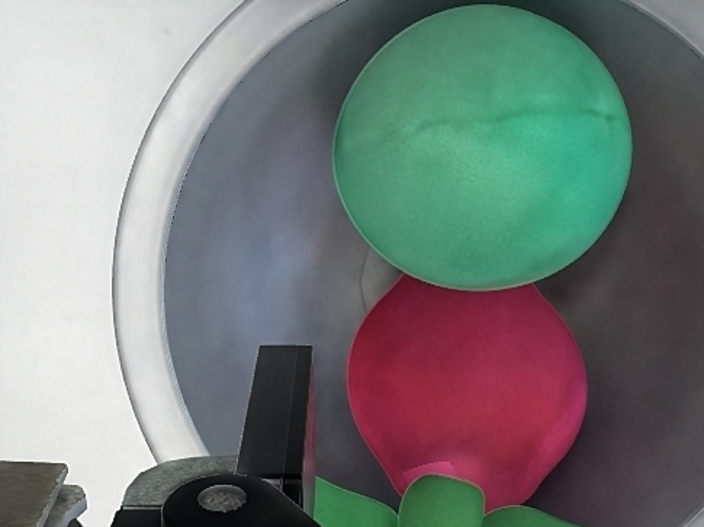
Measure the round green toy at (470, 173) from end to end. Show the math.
Physical size ≈ 6.4 cm
Opposite edges: (418, 278), (548, 18)
Size in the image = √((548 - 418)² + (278 - 18)²) = 291 px
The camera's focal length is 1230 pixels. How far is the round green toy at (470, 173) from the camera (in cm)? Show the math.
Distance = focal length · physical size / size in the image = 1230 · 6.4 / 291 = 27.1 cm
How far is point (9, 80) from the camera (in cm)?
26.5
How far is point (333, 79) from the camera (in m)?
0.302
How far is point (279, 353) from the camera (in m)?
0.155
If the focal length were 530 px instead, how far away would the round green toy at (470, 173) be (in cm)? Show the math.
Distance = focal length · physical size / size in the image = 530 · 6.4 / 291 = 11.7 cm
